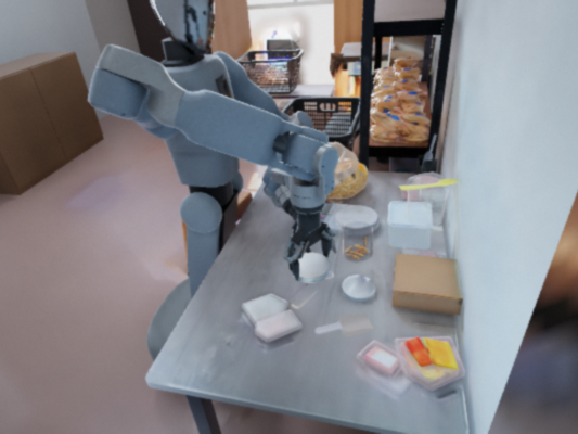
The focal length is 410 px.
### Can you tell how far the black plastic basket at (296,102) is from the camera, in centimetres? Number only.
244.0

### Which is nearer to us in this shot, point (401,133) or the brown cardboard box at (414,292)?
brown cardboard box at (414,292)

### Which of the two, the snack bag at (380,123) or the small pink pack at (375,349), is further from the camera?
snack bag

